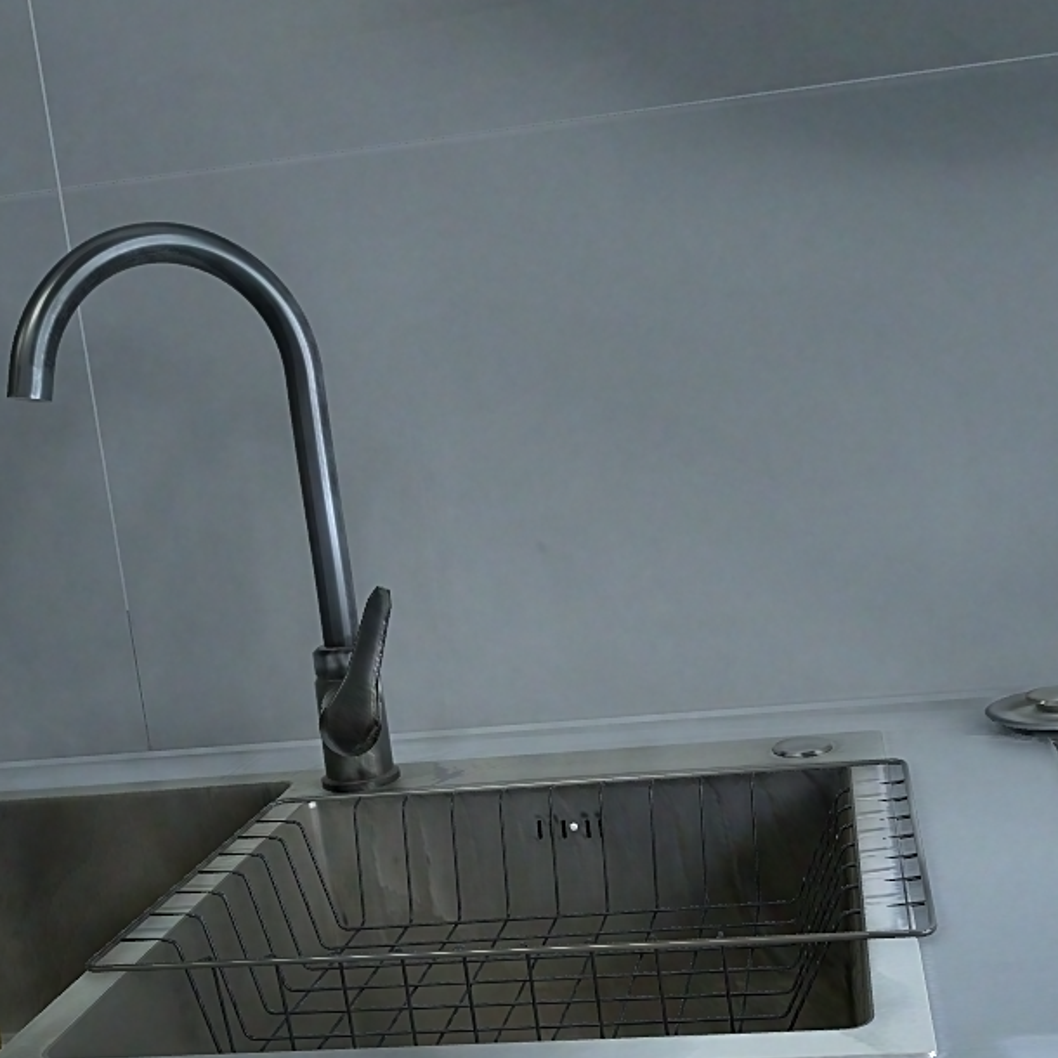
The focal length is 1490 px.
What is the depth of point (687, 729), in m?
1.00
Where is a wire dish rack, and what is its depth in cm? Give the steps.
Position in the image: (205, 963)
Opposite edges: (109, 942), (931, 888)
Apparent span = sqrt((931 - 109)^2 + (942 - 888)^2) = 824 px
Real span: about 39.5 cm
Distance from the camera = focal length * real span / apparent span = 1490 * 39.5 / 824 = 71.4 cm
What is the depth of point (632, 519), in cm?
101.9
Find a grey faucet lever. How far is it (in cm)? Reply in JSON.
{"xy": [342, 732], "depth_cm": 89.1}
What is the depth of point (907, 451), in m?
0.99
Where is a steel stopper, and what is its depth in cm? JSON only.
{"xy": [1020, 715], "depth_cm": 91.4}
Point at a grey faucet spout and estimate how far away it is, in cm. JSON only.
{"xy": [320, 503], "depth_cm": 92.6}
